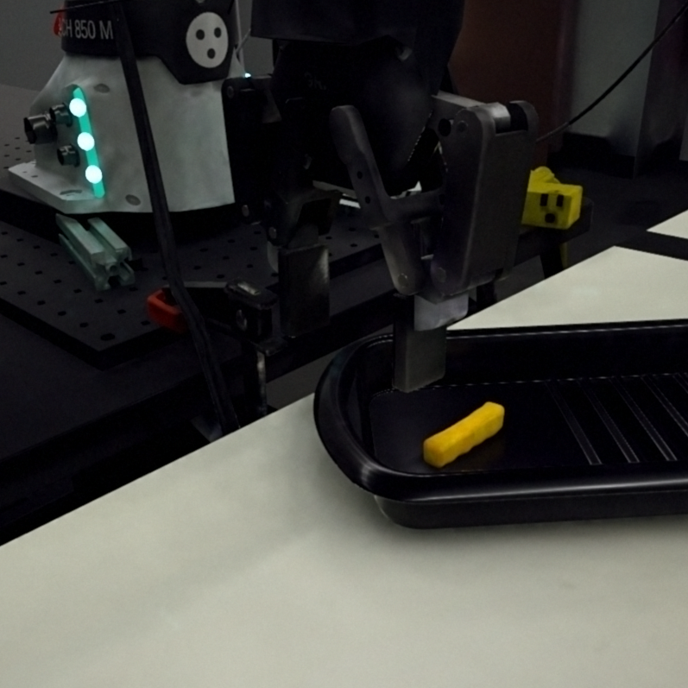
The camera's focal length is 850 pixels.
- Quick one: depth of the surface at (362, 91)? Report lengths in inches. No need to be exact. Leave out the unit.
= 11
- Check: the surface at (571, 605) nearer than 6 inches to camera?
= No.
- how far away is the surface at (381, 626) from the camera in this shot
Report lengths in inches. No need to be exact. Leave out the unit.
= 12
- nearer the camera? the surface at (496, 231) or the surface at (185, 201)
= surface at (496, 231)
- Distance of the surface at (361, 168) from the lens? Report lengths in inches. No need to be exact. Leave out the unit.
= 11
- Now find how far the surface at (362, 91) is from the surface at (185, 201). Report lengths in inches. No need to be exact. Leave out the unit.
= 13
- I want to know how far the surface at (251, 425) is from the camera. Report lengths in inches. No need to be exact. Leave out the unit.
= 17
